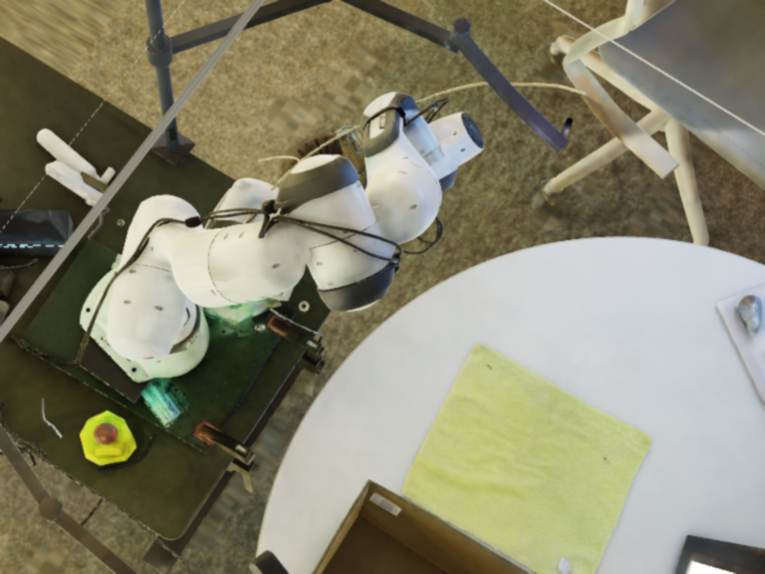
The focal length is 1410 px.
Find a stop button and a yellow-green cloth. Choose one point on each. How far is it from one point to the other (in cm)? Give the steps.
Stop button: pixel (103, 434), depth ≈ 232.5 cm
Yellow-green cloth: pixel (531, 493), depth ≈ 249.3 cm
Difference in the image plane ≈ 73.3 cm
Depth difference = 249.3 - 232.5 = 16.8 cm
Distance = √(difference in the image plane² + depth difference²) = √(73.3² + 16.8²) = 75.2 cm
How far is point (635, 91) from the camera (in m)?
3.389
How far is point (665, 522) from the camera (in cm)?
250.0
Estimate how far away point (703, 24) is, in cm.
307.2
